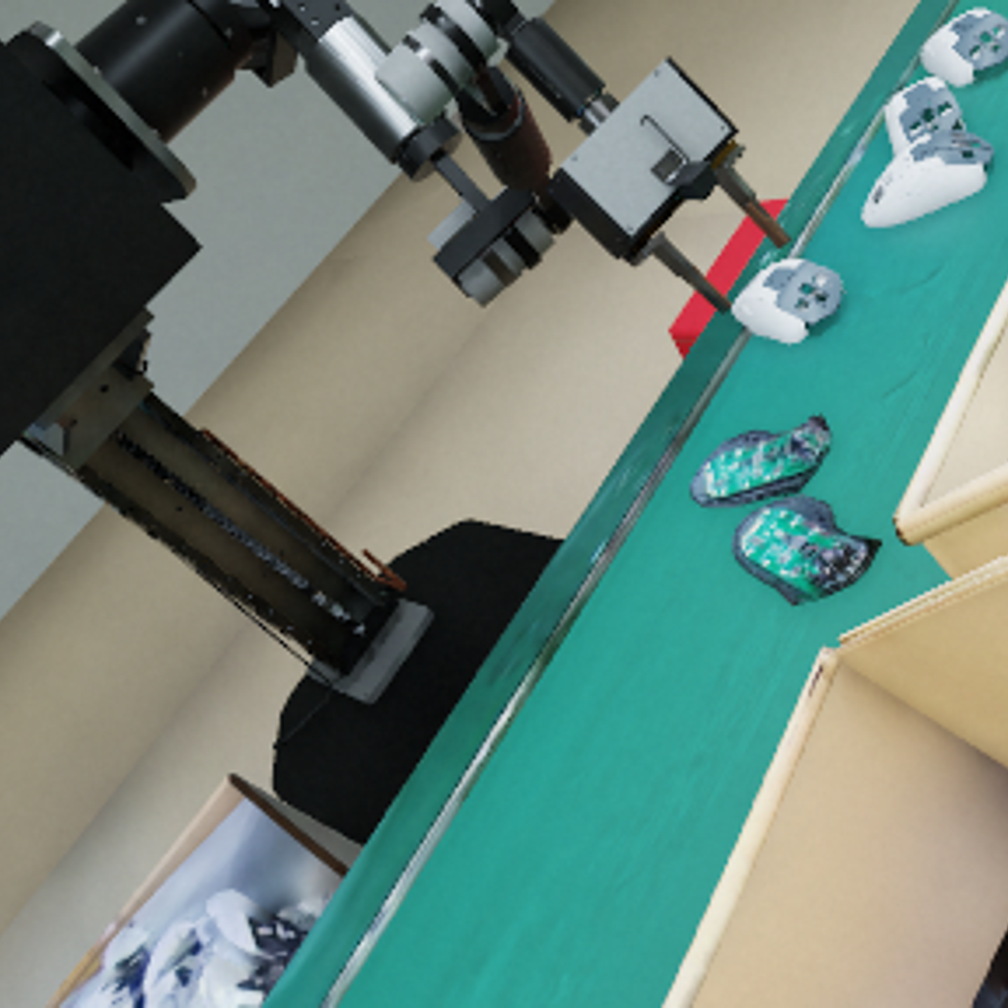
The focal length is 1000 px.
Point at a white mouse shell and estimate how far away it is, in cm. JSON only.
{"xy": [768, 299], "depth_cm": 83.3}
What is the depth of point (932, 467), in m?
0.478
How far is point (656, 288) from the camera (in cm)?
248.0
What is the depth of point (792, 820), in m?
0.408
